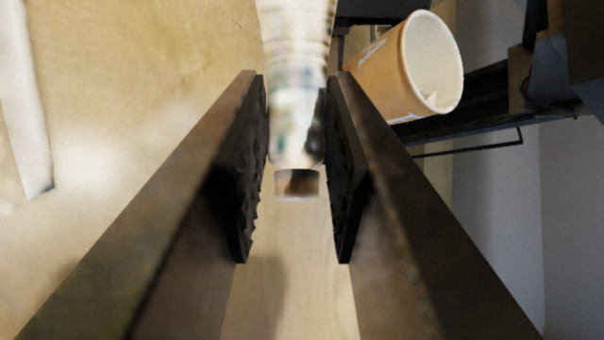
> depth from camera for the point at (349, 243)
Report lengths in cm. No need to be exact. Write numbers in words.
five centimetres
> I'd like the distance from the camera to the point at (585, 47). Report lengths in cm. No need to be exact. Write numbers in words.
twenty-five centimetres
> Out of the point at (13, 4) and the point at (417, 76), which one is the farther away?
the point at (417, 76)
